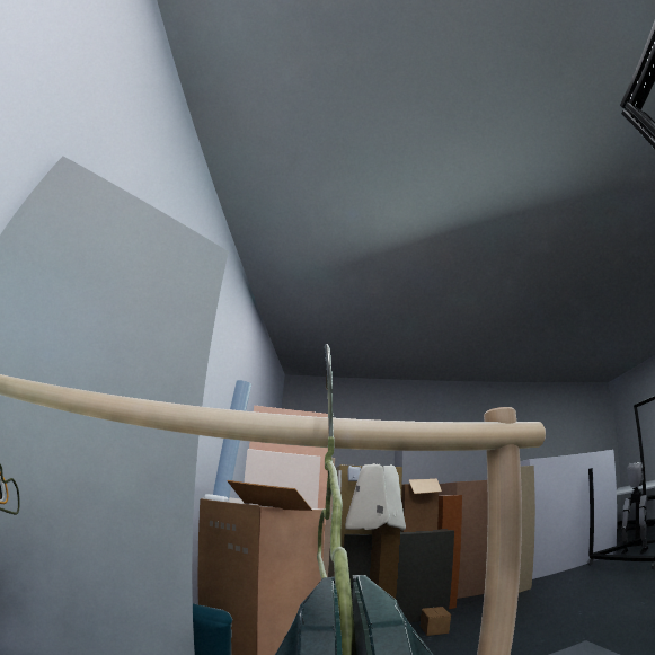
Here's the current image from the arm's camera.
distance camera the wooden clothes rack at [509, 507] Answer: The camera sees the wooden clothes rack at [509, 507] at a depth of 8.7 inches.
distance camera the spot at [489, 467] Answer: The camera sees the spot at [489, 467] at a depth of 9.8 inches.
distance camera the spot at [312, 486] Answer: The camera sees the spot at [312, 486] at a depth of 61.4 inches.
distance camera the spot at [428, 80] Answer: The camera sees the spot at [428, 80] at a depth of 51.6 inches.
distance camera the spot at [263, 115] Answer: The camera sees the spot at [263, 115] at a depth of 61.4 inches.
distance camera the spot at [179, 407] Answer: The camera sees the spot at [179, 407] at a depth of 10.0 inches.
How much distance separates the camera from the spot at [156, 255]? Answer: The depth at the spot at [156, 255] is 35.5 inches.
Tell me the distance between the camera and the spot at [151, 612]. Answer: The spot at [151, 612] is at a depth of 20.8 inches.
